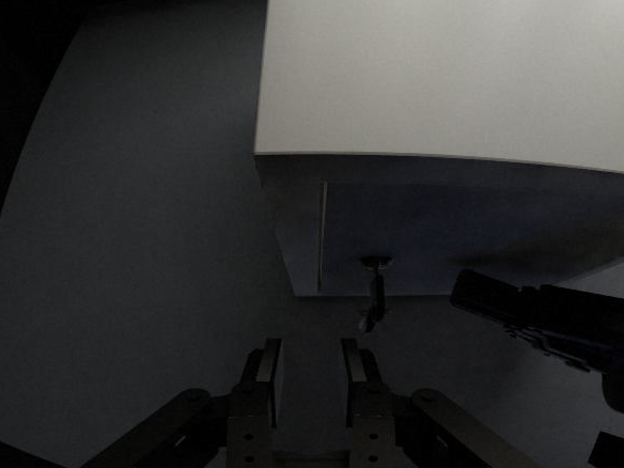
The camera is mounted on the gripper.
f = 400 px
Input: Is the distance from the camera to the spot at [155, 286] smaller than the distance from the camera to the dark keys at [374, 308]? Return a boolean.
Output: False
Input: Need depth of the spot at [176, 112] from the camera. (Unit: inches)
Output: 16 in
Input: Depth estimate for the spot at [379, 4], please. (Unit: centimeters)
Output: 13 cm
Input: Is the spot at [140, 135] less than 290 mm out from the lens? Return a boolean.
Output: False
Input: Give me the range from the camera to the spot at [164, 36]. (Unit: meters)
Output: 0.45 m
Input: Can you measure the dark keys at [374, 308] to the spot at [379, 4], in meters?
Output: 0.16 m
